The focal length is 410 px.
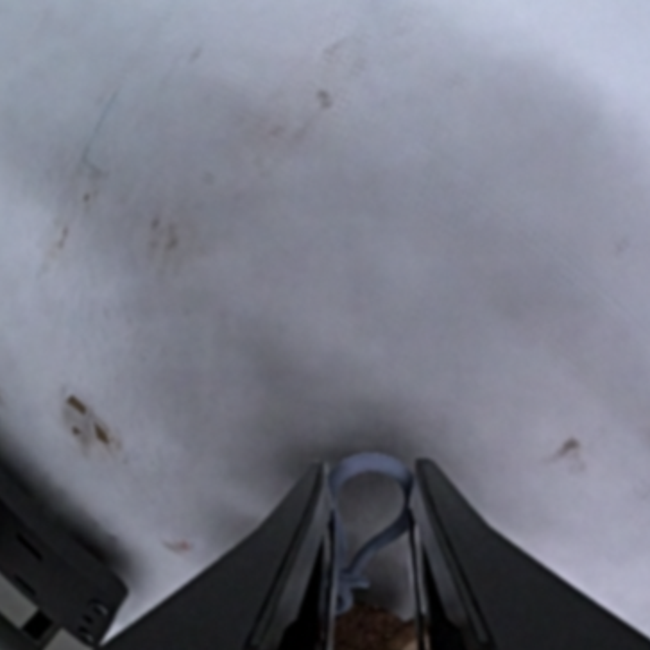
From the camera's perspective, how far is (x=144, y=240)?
0.343 ft

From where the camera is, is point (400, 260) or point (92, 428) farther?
point (92, 428)

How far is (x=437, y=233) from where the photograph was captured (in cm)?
9.2

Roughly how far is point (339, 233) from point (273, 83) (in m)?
0.044

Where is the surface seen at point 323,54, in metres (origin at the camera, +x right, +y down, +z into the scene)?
(-0.002, -0.068, 0.087)

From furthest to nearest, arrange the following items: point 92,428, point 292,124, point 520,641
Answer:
point 92,428, point 292,124, point 520,641

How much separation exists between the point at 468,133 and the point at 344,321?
56mm

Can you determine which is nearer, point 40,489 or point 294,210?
point 294,210

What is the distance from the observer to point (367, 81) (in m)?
0.087

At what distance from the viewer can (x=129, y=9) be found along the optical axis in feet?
0.299

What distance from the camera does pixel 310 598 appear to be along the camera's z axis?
0.239 ft

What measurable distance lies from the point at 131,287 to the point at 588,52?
14.2 cm

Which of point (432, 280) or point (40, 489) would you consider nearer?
point (432, 280)

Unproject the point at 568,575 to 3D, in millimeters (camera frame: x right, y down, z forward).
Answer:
(85, 87, 105)

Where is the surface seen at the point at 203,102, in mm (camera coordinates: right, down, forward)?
(-33, -59, 94)

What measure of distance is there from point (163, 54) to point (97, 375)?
9.9cm

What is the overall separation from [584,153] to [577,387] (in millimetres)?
62

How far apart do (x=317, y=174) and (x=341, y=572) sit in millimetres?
97

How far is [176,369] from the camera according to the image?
11.1cm

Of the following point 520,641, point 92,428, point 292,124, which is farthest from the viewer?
point 92,428

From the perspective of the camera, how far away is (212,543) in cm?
12.3

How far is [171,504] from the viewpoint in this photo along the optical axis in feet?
0.401

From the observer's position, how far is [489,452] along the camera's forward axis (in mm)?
100
